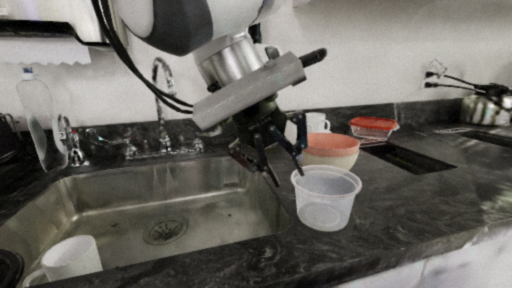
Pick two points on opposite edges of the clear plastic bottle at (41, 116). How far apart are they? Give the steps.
Physical size ≈ 24.5 cm
Edge pixels: (30, 80), (58, 170)
Size in the image = √((58 − 30)² + (170 − 80)²) = 94 px
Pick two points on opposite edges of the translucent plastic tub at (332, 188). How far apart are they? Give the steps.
Physical size ≈ 12.6 cm
Edge pixels: (326, 165), (326, 231)
Size in the image = 231 − 165 = 66 px
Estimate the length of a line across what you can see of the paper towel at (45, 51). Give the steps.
Physical size ≈ 6.3 cm
Edge pixels: (45, 38), (45, 65)
Size in the image = 65 − 38 = 27 px
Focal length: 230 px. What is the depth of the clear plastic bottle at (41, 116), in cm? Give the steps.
Depth = focal length × physical size / size in the image = 230 × 24.5 / 94 = 59.9 cm
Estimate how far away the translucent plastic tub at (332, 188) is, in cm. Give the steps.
Depth = focal length × physical size / size in the image = 230 × 12.6 / 66 = 43.9 cm
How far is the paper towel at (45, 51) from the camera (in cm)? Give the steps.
Depth = focal length × physical size / size in the image = 230 × 6.3 / 27 = 53.7 cm
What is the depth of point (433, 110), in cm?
107.2
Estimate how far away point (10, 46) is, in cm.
51.0
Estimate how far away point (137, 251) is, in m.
0.542
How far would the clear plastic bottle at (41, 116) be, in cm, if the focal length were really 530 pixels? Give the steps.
Depth = focal length × physical size / size in the image = 530 × 24.5 / 94 = 138.1 cm
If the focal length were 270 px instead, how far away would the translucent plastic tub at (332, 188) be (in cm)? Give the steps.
Depth = focal length × physical size / size in the image = 270 × 12.6 / 66 = 51.5 cm
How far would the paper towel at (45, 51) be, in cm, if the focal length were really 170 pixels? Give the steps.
Depth = focal length × physical size / size in the image = 170 × 6.3 / 27 = 39.7 cm
